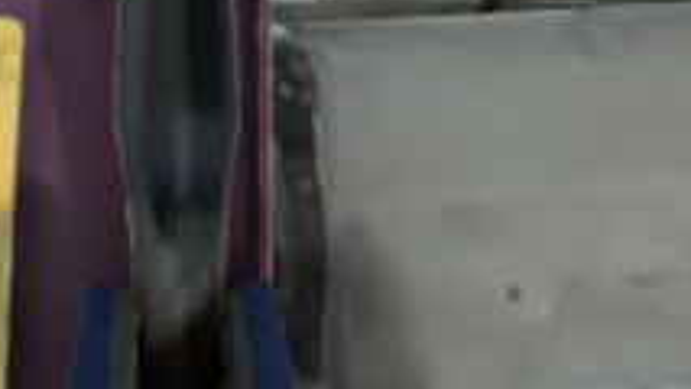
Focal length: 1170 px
1. How far is the spot at column 459, row 89 beyond the red capped screwdriver @ column 176, row 303 as seen from the camera (cm)? Tell me briefly.
By about 6.3cm.
2. How far is the spot at column 650, row 299 beyond the spot at column 82, row 345 as seen from the camera (cm)? Tell me briefly.
By about 6.8cm.
3. depth from camera for the spot at column 452, row 147
Report lengths in cm. Tell me briefly.
20.9cm.
4. Estimate the camera's range to the spot at column 420, row 322. Report lengths in cm. Answer in a sentence.
It's 20.0cm away.
